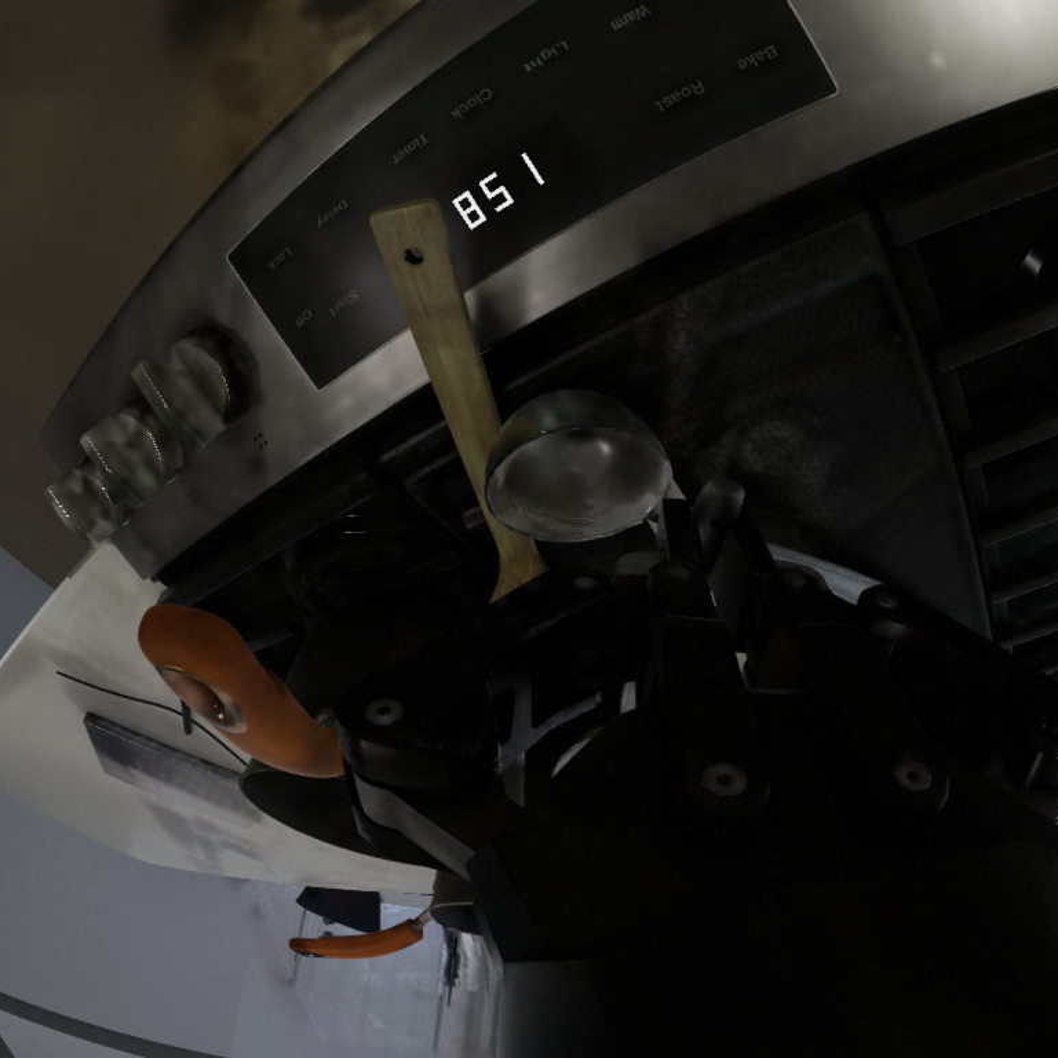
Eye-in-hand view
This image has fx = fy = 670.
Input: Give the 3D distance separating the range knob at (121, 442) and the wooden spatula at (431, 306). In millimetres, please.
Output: 224 millimetres
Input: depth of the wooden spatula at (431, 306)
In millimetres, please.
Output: 225 millimetres
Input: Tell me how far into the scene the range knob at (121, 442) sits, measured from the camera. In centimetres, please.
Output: 30.8 centimetres
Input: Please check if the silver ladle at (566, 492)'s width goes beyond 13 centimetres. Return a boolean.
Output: False
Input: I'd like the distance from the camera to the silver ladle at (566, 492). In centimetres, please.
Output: 28.0 centimetres
